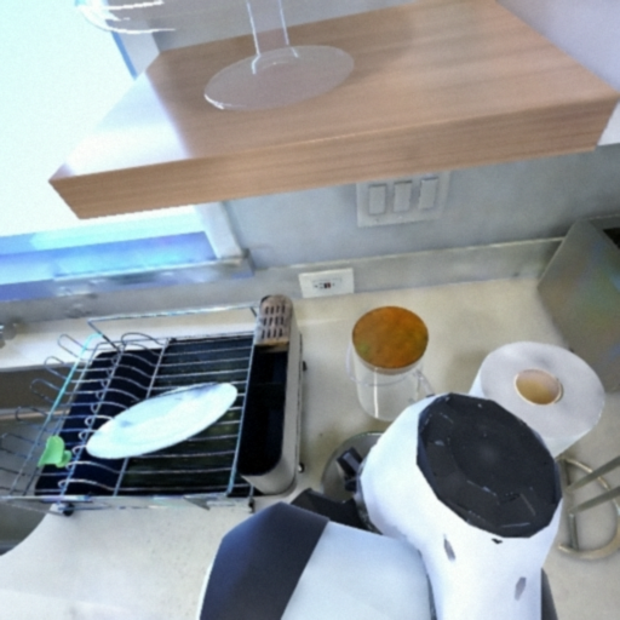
From where the picture was taken, point <127, 263> is about 79.1 cm away.
Relative to the camera, point <346, 305> sits at a depth of 83.2 cm.
From the viewpoint of this photo, the green utensil at <57, 451> is 57.9 cm away.
In camera coordinates, the dish rack at <253, 447> has a depth of 51.3 cm.
